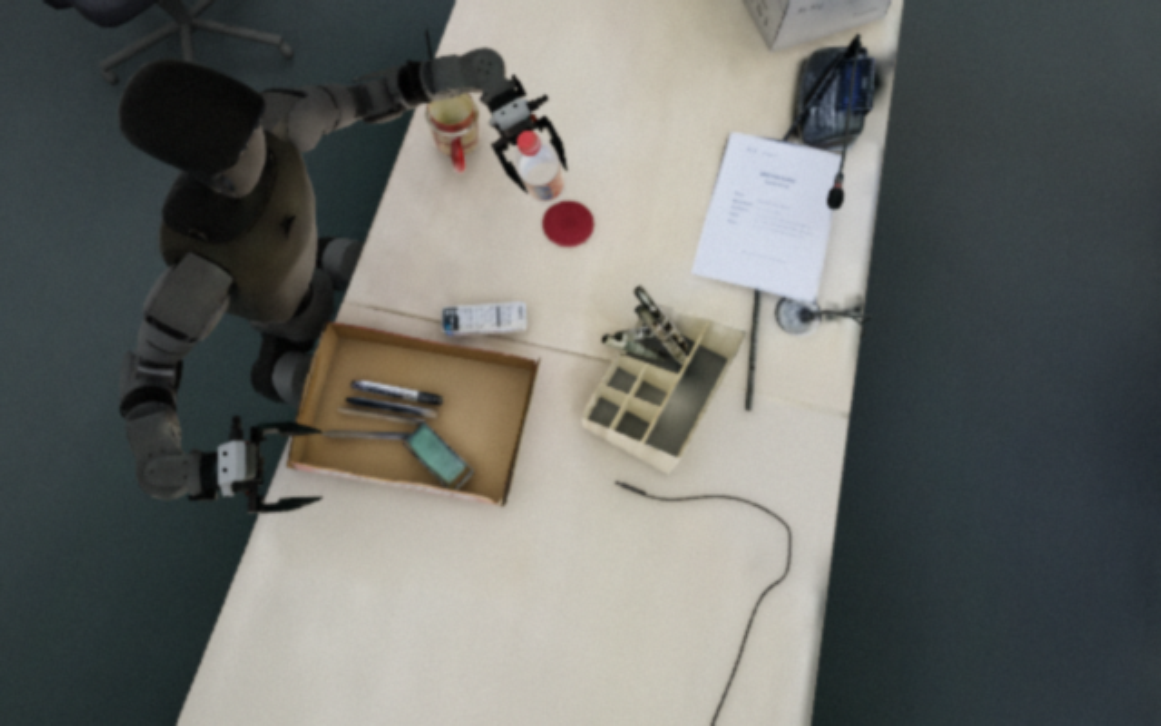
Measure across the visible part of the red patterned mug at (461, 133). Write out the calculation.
Physical size ≈ 8.4 cm
Edge pixels: (433, 141), (480, 128)
Size in the image = √((480 - 433)² + (141 - 128)²) = 49 px
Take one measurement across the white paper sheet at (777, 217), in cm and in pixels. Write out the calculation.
Physical size ≈ 21.1 cm
Edge pixels: (709, 200), (829, 230)
Size in the image = √((829 - 709)² + (230 - 200)²) = 124 px
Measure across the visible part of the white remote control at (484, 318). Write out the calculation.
Physical size ≈ 13.3 cm
Edge pixels: (442, 321), (525, 316)
Size in the image = √((525 - 442)² + (321 - 316)²) = 83 px
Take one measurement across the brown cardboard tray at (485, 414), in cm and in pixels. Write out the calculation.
Physical size ≈ 33.9 cm
Edge pixels: (303, 393), (524, 433)
Size in the image = √((524 - 303)² + (433 - 393)²) = 225 px
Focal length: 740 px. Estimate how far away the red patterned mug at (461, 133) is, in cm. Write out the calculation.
Distance = focal length · physical size / size in the image = 740 · 8.4 / 49 = 126.9 cm
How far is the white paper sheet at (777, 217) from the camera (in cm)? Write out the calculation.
Distance = focal length · physical size / size in the image = 740 · 21.1 / 124 = 125.9 cm
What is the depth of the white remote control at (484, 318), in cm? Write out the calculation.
Distance = focal length · physical size / size in the image = 740 · 13.3 / 83 = 118.6 cm
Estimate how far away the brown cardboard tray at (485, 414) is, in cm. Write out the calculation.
Distance = focal length · physical size / size in the image = 740 · 33.9 / 225 = 111.5 cm
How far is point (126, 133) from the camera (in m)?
0.76
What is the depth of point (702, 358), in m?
1.20
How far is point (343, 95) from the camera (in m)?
1.06
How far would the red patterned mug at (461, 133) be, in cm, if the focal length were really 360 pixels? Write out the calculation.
Distance = focal length · physical size / size in the image = 360 · 8.4 / 49 = 61.7 cm
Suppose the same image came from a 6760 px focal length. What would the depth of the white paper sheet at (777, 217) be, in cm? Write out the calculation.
Distance = focal length · physical size / size in the image = 6760 · 21.1 / 124 = 1150.3 cm
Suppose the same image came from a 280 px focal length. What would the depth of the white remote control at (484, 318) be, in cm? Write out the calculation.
Distance = focal length · physical size / size in the image = 280 · 13.3 / 83 = 44.9 cm
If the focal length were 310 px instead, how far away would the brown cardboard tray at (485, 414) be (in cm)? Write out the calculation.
Distance = focal length · physical size / size in the image = 310 · 33.9 / 225 = 46.7 cm
